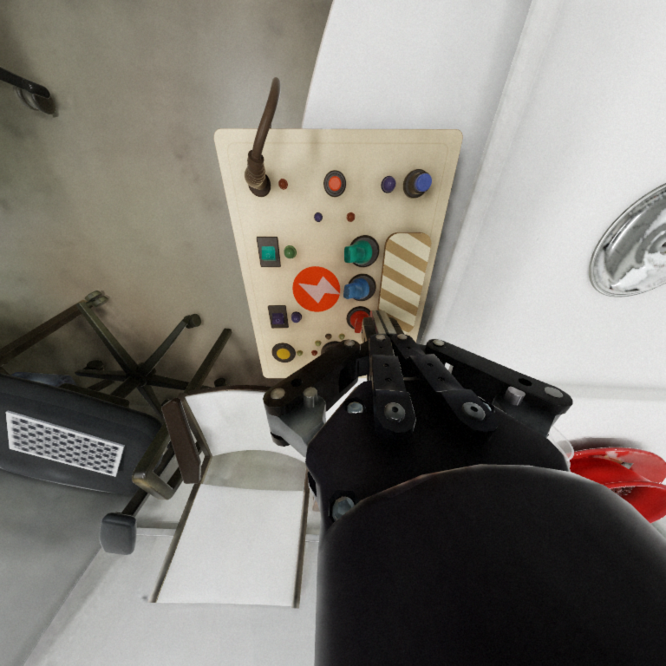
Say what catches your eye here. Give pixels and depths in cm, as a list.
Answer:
- guest chair [242, 551]: 78.9 cm
- checked board [37, 434]: 65.2 cm

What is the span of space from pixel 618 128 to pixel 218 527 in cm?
123.6

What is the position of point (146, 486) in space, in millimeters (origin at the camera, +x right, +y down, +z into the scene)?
(-518, 425, 622)

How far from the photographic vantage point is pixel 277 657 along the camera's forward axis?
65.9 cm

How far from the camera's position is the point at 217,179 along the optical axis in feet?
2.54

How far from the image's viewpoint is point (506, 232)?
18.2cm

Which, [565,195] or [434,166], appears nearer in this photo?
[434,166]

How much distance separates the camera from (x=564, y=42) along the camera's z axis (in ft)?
0.43

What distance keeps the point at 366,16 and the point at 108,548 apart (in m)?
1.22

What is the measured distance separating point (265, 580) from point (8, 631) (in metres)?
0.64

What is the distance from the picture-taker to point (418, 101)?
146 millimetres

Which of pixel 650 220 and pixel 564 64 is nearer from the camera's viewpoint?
pixel 564 64

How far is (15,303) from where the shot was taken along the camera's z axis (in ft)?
3.32

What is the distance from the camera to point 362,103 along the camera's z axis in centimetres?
14.7

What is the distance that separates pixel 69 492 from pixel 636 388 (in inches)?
59.63

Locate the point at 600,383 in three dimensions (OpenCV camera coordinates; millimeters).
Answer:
(317, 60, 266)

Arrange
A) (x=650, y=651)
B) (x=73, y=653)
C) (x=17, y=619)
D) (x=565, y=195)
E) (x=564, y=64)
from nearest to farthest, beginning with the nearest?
(x=650, y=651), (x=564, y=64), (x=565, y=195), (x=17, y=619), (x=73, y=653)

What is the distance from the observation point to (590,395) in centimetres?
25.2
